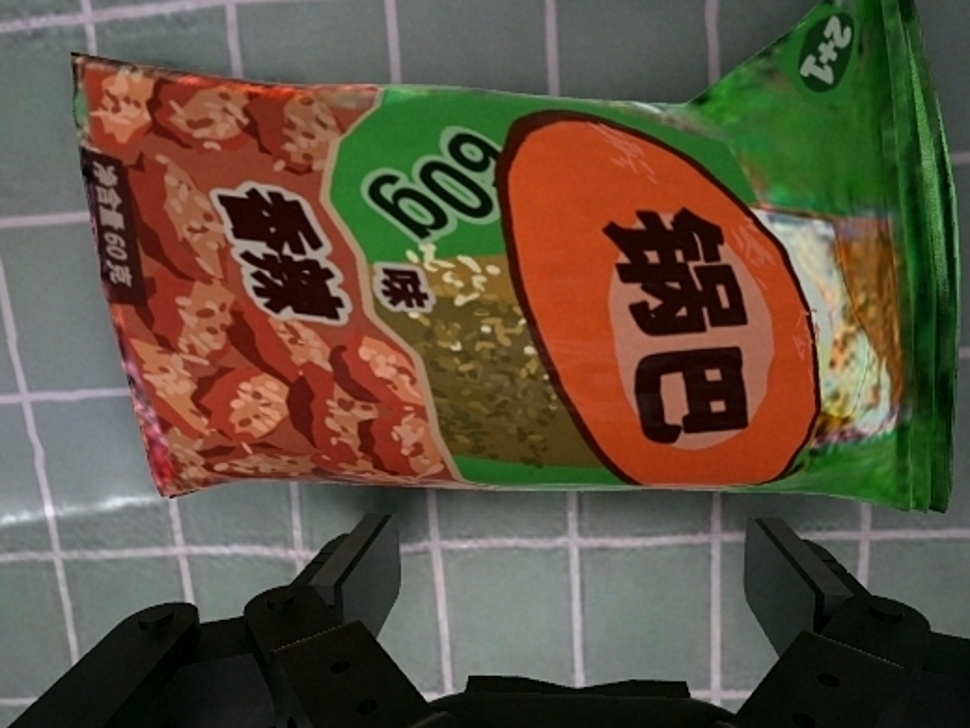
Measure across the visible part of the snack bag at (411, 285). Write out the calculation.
True size ~ 18.4 cm
Edges: (108, 305), (958, 251)
Apparent size = sqrt((958 - 108)**2 + (305 - 251)**2) = 852 px
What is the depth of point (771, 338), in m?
0.103
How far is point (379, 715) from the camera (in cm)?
6.6
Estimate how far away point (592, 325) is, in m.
0.101
